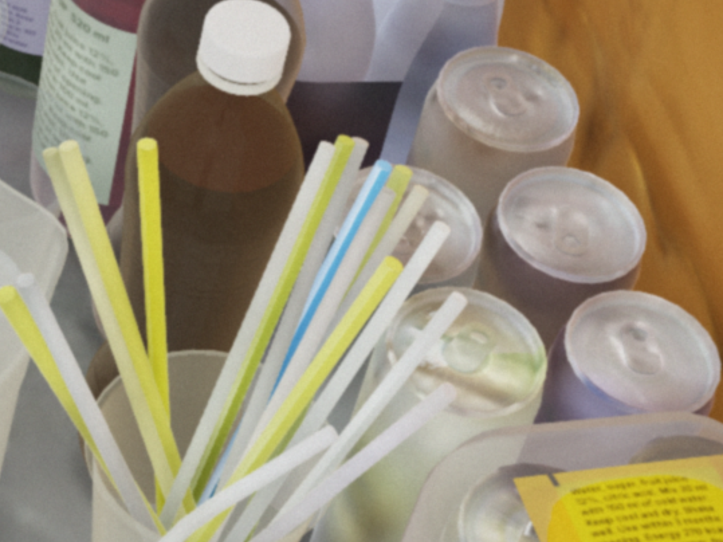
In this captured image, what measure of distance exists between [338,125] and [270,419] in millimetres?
173

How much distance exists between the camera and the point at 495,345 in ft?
2.275

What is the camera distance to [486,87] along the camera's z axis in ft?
2.556

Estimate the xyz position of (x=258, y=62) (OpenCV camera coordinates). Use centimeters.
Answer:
(-3.1, -6.3, 65.4)

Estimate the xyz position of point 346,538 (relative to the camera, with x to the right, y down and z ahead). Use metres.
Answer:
(-0.005, 0.091, 0.734)

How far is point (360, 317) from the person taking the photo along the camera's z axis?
0.643 m

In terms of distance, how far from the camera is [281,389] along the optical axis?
2.267 feet

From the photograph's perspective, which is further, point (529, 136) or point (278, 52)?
point (529, 136)

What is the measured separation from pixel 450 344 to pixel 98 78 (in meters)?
0.200

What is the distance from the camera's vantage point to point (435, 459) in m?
0.685

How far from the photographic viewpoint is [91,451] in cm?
67.0

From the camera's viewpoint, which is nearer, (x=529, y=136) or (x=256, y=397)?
(x=256, y=397)

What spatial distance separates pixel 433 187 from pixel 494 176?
0.035 metres

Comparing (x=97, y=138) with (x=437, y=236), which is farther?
(x=97, y=138)

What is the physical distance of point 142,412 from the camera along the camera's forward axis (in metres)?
0.699

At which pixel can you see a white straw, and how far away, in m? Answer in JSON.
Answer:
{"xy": [319, 409], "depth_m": 0.692}

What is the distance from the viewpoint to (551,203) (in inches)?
29.51

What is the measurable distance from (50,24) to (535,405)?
0.258 metres
